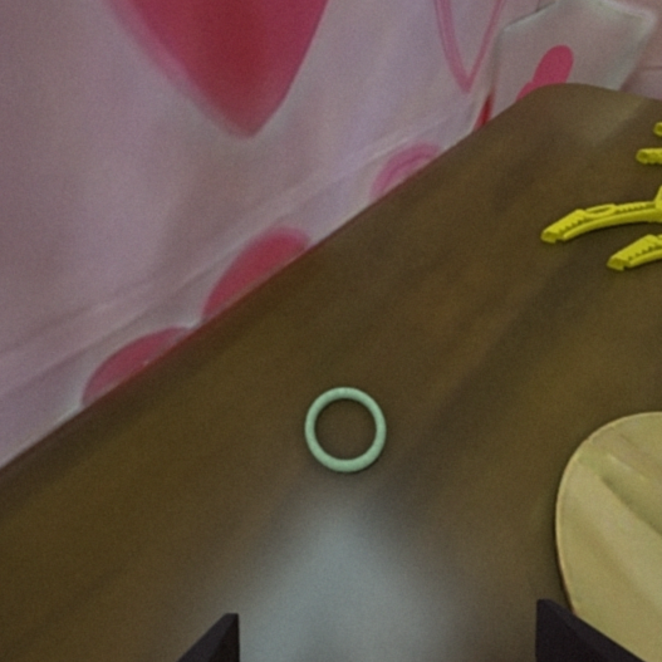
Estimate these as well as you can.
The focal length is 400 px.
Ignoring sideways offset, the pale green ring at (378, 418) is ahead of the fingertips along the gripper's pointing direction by twelve centimetres.
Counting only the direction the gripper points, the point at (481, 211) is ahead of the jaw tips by twenty-five centimetres.
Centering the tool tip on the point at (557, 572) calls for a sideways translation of eight centimetres to the right.
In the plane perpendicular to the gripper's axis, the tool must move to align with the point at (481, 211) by ten centimetres to the right and twelve centimetres up.
